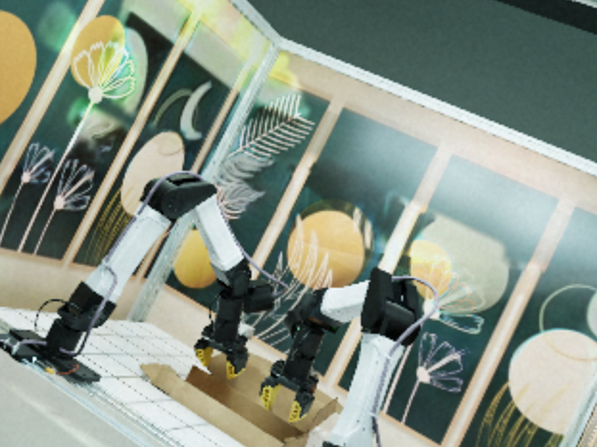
Okay, the spot at (548, 357) versus the spot at (304, 114): which one's closer to the camera? Answer in JSON.
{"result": "spot at (548, 357)"}
Find the distance between the spot at (179, 94) and the camera. (in metres) Answer in JSON.
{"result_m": 2.14}
Along the viewing direction, how far away is the spot at (498, 273) in metres? Answer in JSON.
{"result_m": 2.12}
What distance is there between the spot at (83, 196) and the spot at (498, 273) in metres? Answer in JSON.
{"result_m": 1.08}
is the camera less than 0.8 meters away from the spot at (83, 196)
Answer in JSON.
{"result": false}
